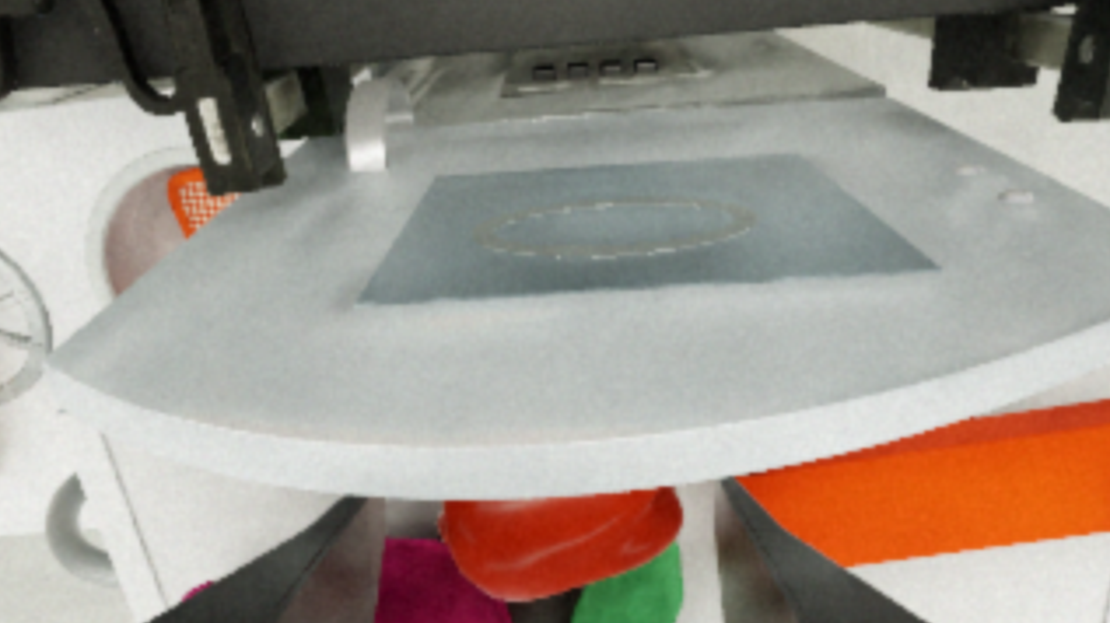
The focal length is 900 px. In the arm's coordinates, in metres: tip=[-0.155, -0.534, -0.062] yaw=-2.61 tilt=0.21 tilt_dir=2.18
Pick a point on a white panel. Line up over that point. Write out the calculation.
White panel: pixel (439, 250)
Going straight down, the gripper lands at: (551, 437)
Error right in the picture ≈ -0.029 m
Error up in the picture ≈ 0.030 m
Picture right, in the arm's axes = (cos(yaw), sin(yaw)) = (cos(-2.61), sin(-2.61)) = (-0.862, -0.507)
Picture up, in the arm's axes = (-sin(yaw), cos(yaw)) = (0.507, -0.862)
Move = error right * picture right + error up * picture up = -0.029 * (-0.862, -0.507) + 0.030 * (0.507, -0.862) = (0.040, -0.011) m
New position = tip + move = (-0.155, -0.534) + (0.040, -0.011) = (-0.115, -0.545) m
Distance to move = sqrt(0.040^2 + (-0.011)^2) = 0.041 m
Already lined up (within 0.02 m)? 0.041 >= 0.02, so no
